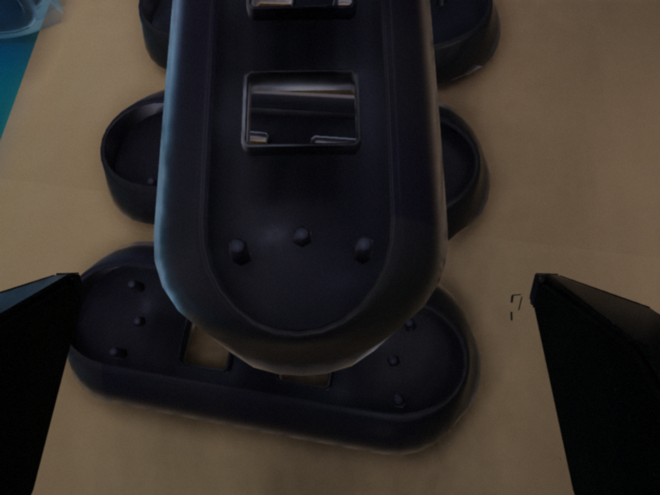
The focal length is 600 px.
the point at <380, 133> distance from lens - 5.5 inches
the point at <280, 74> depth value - 5.6 inches
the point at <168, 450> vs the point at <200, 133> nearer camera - the point at <200, 133>
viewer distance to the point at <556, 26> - 9.4 inches
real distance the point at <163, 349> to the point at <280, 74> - 5.0 inches
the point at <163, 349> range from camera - 8.9 inches
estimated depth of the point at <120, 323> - 9.2 inches
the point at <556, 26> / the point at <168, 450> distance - 8.7 inches
